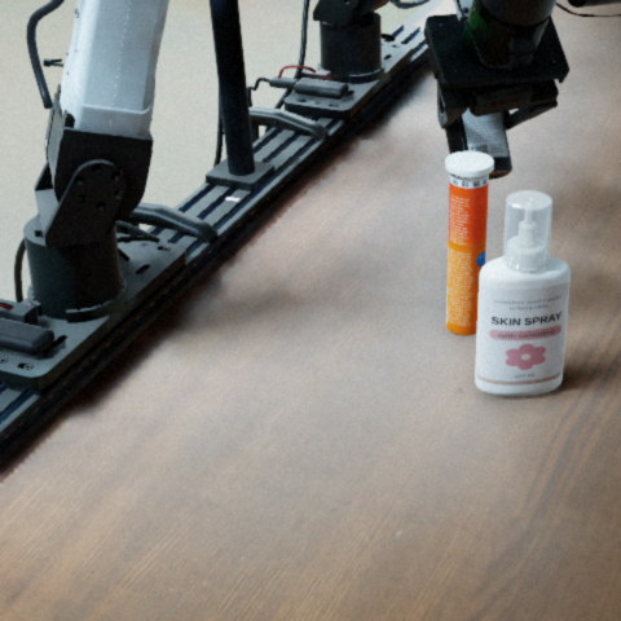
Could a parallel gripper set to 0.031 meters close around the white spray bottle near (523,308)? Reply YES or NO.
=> NO
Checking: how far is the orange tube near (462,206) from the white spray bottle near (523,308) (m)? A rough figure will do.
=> 0.10
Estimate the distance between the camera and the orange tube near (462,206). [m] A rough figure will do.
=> 0.90
